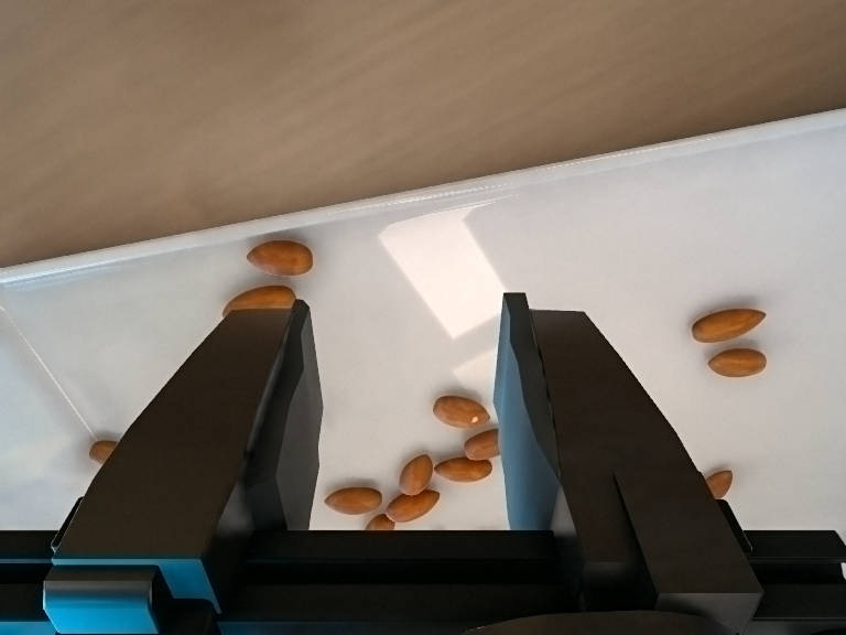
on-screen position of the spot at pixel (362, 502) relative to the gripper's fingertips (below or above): Below.
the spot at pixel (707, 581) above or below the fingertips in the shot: Below.
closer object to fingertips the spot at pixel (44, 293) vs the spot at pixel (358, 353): The spot at pixel (358, 353).
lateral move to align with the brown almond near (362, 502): Left: 2.0 cm.
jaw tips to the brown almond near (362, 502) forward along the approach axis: 6.0 cm.
